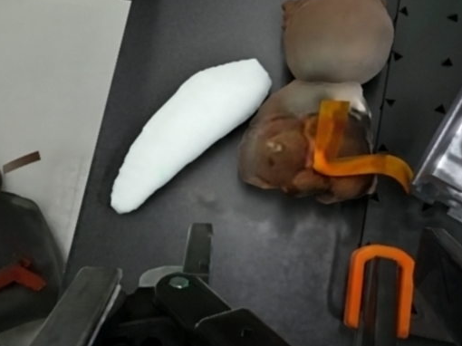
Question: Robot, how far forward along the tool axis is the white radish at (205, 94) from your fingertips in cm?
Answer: The white radish is 9.1 centimetres ahead.

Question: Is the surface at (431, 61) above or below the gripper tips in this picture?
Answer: The surface at (431, 61) appears above the gripper tips in the picture.

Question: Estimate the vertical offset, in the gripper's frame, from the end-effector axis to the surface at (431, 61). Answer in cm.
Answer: The up/down move of the end effector in its own frame that lines it up with the surface at (431, 61) is 5.4 centimetres up.

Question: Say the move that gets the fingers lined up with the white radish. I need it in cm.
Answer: 4.1 centimetres left and 3.8 centimetres up in the gripper's own frame.

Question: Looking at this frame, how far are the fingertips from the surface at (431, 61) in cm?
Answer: About 13.8 centimetres straight-line.

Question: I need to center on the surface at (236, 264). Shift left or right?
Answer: Looks like left.

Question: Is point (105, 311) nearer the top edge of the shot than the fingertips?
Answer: No.

